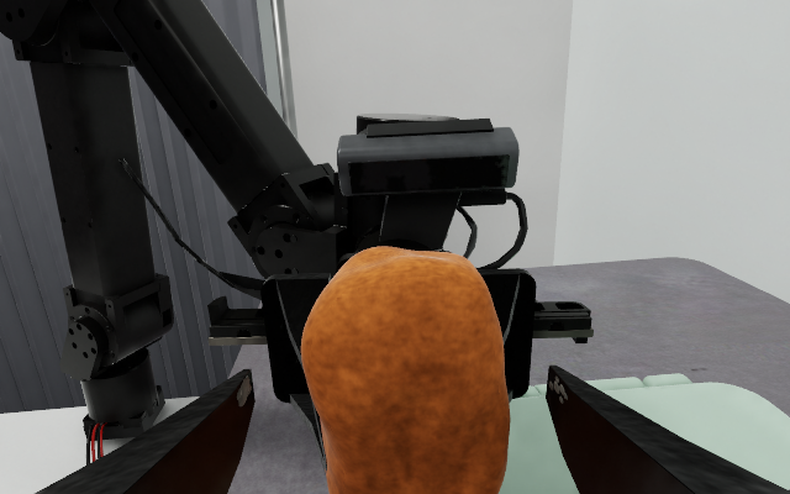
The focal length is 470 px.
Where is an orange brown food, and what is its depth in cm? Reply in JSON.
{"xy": [409, 406], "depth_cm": 10.9}
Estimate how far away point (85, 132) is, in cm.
35.5
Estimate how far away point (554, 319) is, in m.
0.209
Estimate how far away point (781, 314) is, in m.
0.657
